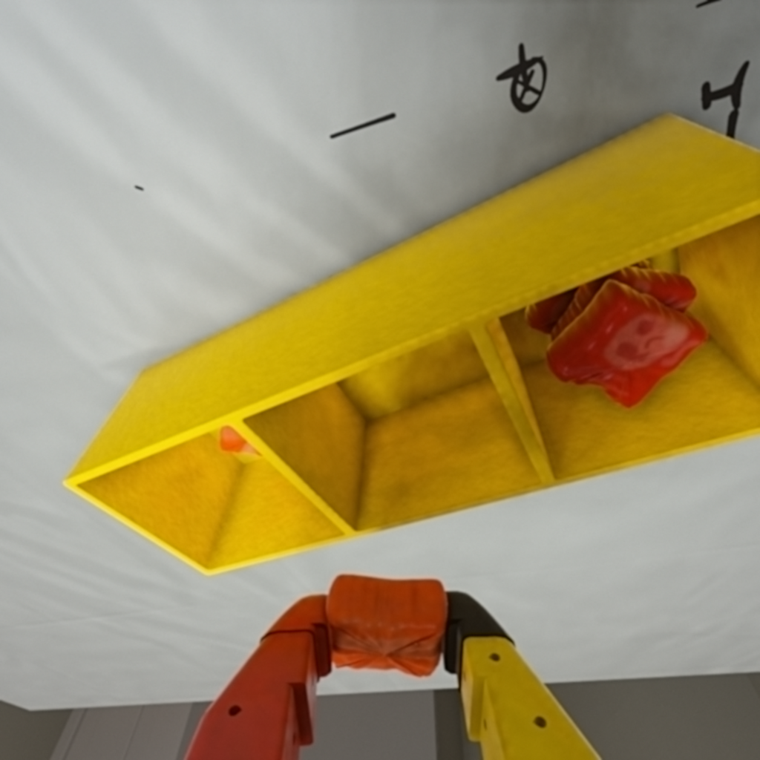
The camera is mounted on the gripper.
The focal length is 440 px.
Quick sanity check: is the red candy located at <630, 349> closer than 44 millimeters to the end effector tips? no
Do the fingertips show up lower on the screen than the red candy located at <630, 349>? yes
